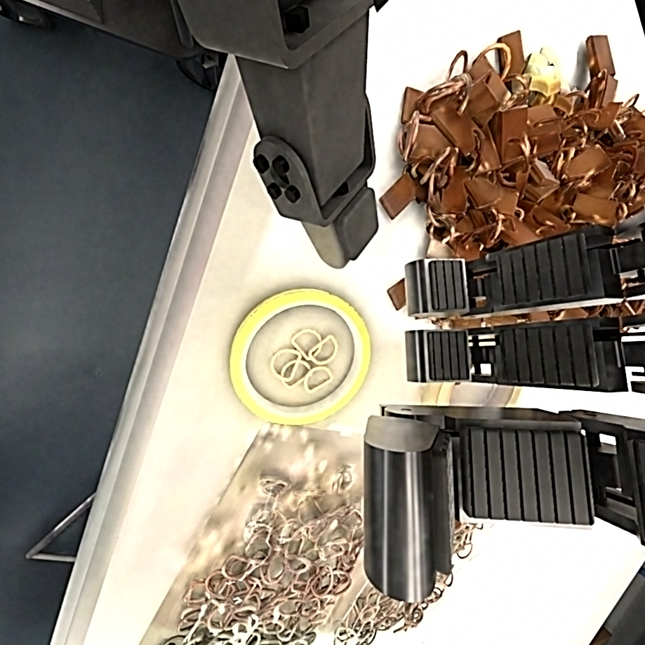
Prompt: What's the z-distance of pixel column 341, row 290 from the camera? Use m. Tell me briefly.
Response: The camera sees pixel column 341, row 290 at a depth of 0.162 metres.

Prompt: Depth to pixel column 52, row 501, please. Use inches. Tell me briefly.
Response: Along the camera's viewing axis, pixel column 52, row 501 is 32.4 inches out.

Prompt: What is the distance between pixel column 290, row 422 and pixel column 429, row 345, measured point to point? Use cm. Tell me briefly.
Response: distance from pixel column 290, row 422 to pixel column 429, row 345 is roughly 10.6 centimetres

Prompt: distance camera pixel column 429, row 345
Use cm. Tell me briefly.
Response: Pixel column 429, row 345 appears at a camera distance of 10.2 centimetres.

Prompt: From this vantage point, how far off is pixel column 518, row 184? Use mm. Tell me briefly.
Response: The range from the camera to pixel column 518, row 184 is 154 millimetres.

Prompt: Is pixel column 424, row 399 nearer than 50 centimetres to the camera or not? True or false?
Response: True

